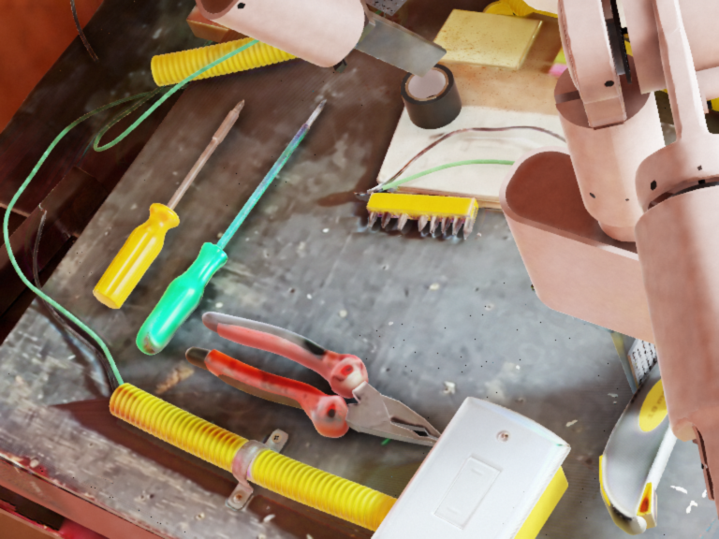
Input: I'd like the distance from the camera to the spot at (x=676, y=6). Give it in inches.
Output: The range from the camera to the spot at (x=676, y=6) is 28.6 in.
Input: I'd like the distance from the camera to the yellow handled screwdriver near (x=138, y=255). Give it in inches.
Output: The range from the camera to the yellow handled screwdriver near (x=138, y=255) is 47.5 in.
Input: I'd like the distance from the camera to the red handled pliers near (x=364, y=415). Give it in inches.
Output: The range from the camera to the red handled pliers near (x=364, y=415) is 42.9 in.
